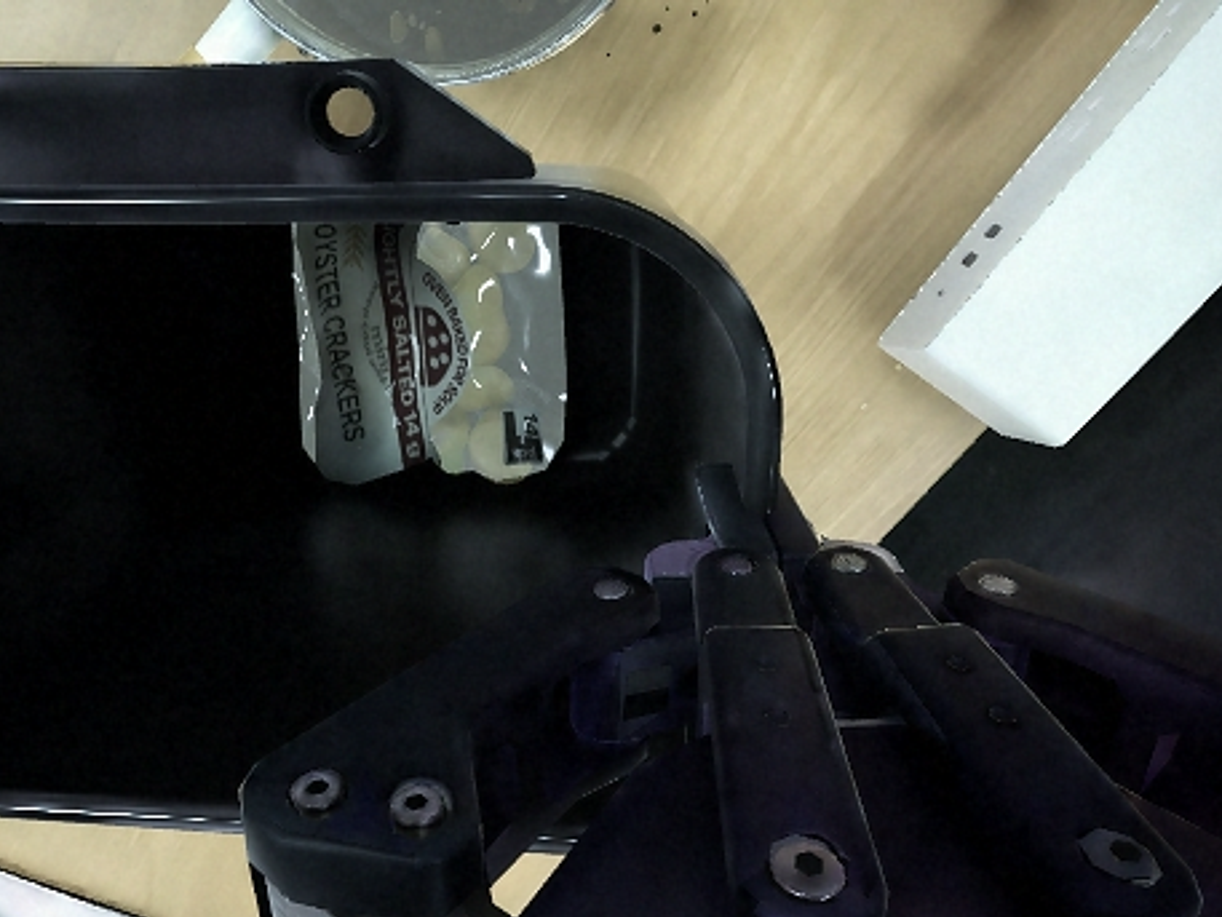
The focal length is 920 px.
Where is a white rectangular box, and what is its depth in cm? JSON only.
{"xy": [1046, 322], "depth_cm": 36.4}
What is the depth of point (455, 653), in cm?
10.7
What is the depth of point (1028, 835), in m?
0.077
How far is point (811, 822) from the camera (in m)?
0.077
